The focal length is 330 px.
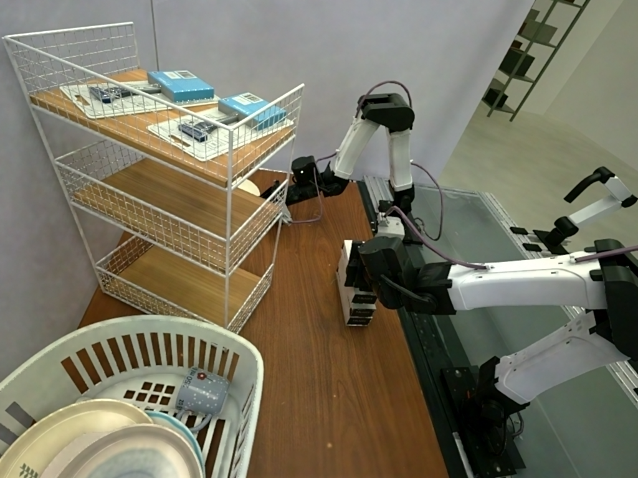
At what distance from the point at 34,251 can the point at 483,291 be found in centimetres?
65.8

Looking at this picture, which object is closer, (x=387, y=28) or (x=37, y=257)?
(x=37, y=257)

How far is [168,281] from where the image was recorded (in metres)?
0.731

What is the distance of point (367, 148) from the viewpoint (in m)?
1.222

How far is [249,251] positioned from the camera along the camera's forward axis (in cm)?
54.6

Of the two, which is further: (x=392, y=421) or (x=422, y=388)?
(x=422, y=388)

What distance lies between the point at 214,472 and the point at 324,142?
100.8 centimetres

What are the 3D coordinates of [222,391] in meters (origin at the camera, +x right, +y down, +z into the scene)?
(-0.160, 0.252, 0.536)

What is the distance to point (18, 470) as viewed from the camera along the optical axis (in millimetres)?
419

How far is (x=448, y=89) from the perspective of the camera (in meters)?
1.100

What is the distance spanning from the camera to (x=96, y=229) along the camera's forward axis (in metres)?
0.674

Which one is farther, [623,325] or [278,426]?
[278,426]

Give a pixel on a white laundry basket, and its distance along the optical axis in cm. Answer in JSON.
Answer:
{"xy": [38, 399], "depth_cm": 45.2}

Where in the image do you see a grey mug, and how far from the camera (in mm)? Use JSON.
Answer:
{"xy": [204, 399], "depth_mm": 525}

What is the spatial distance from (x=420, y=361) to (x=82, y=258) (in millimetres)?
740

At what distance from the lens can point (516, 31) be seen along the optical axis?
998 millimetres

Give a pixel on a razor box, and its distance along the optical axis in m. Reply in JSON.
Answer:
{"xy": [361, 322], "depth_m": 0.772}

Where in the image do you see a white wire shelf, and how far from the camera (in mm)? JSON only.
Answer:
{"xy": [230, 142], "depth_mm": 342}

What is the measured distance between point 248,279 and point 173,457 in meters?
0.387

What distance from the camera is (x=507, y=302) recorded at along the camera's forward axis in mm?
459

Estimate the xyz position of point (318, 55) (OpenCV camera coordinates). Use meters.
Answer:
(-0.001, -0.559, 0.987)
